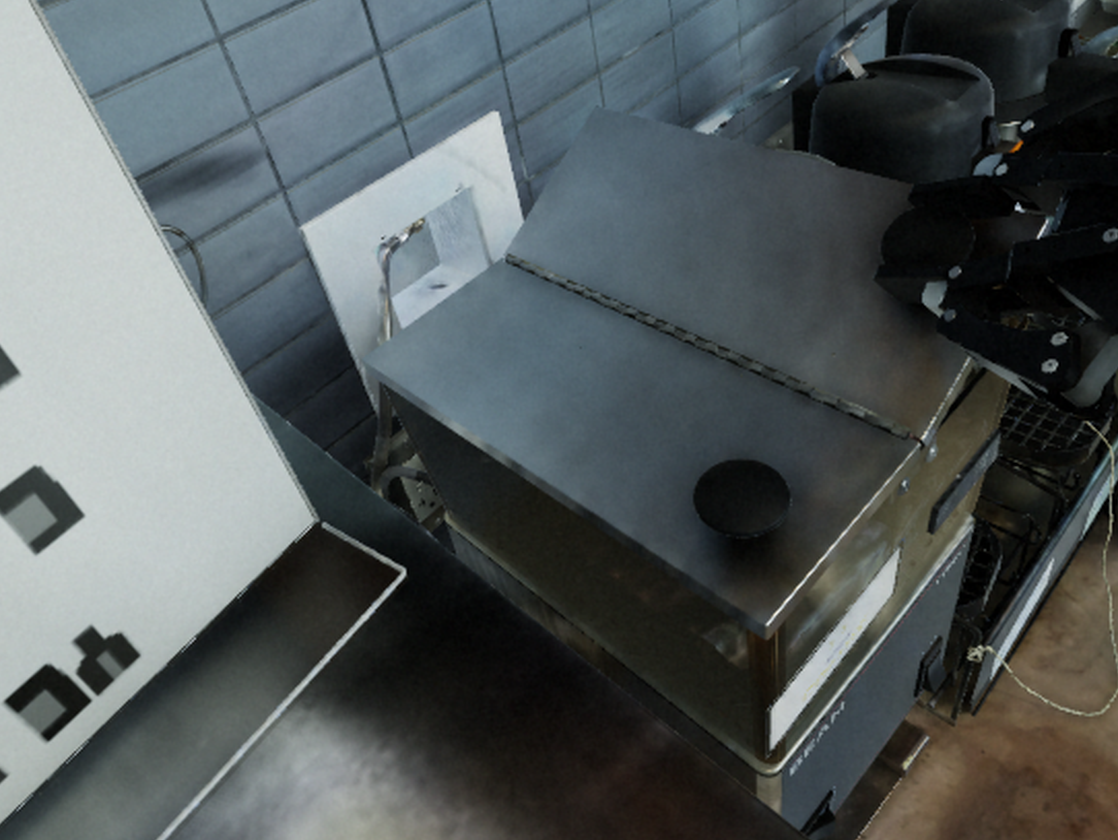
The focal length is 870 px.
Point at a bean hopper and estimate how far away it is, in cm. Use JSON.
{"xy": [578, 440], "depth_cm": 40.3}
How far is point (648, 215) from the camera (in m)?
0.483
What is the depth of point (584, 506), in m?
0.374
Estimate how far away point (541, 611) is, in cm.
52.7
